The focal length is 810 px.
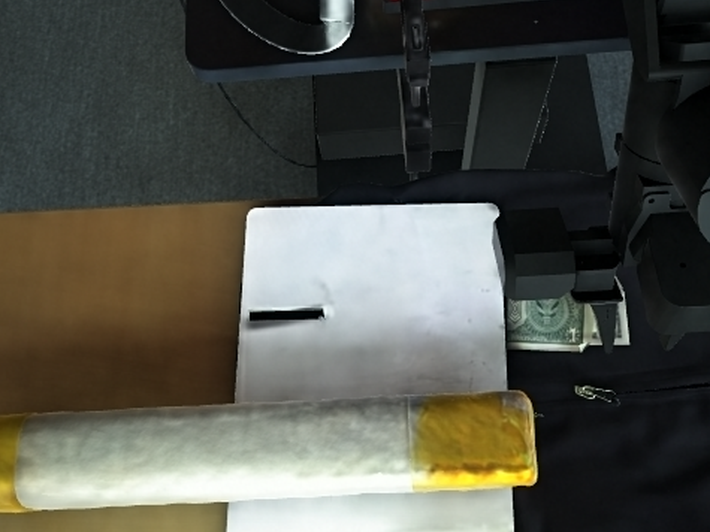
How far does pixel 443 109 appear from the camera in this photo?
126.5 cm

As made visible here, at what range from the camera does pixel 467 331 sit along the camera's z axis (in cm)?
60.4

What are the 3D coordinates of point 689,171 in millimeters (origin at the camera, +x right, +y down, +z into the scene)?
(145, -41, 351)

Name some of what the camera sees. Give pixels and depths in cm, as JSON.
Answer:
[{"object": "long roll", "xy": [168, 458], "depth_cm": 53.3}]

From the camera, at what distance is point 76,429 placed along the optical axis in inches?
21.49

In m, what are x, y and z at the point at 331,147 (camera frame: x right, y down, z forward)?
(-0.038, -0.190, 1.305)

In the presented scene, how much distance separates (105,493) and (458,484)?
0.230 m

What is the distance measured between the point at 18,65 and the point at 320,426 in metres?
1.313

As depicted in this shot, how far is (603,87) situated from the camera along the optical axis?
148.1 centimetres

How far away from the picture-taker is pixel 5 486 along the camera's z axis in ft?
1.764

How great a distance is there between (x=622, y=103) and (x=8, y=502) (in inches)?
49.32

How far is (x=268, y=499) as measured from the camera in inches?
22.71

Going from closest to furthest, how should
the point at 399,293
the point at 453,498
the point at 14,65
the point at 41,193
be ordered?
the point at 453,498
the point at 399,293
the point at 41,193
the point at 14,65

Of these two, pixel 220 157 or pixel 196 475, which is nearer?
pixel 196 475

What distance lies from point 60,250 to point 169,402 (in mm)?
162

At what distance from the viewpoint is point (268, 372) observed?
1.987 ft

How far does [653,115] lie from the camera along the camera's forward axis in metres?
0.408

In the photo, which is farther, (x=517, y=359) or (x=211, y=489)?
(x=517, y=359)
